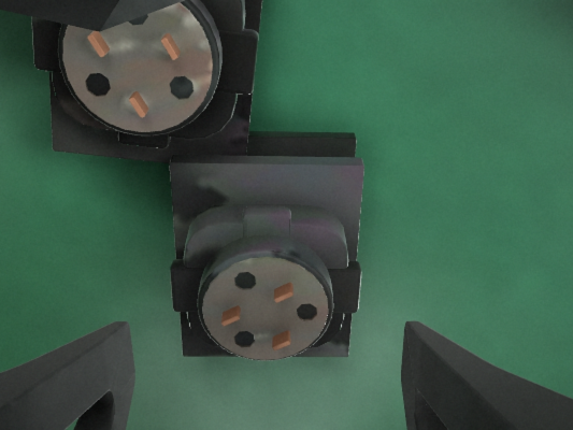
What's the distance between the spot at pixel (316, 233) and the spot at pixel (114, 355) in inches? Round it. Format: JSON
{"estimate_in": 2}
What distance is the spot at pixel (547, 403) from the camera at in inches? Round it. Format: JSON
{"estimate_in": 3}
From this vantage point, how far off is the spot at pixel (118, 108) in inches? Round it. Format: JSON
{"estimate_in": 5}
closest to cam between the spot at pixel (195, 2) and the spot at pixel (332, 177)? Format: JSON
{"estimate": "spot at pixel (195, 2)"}
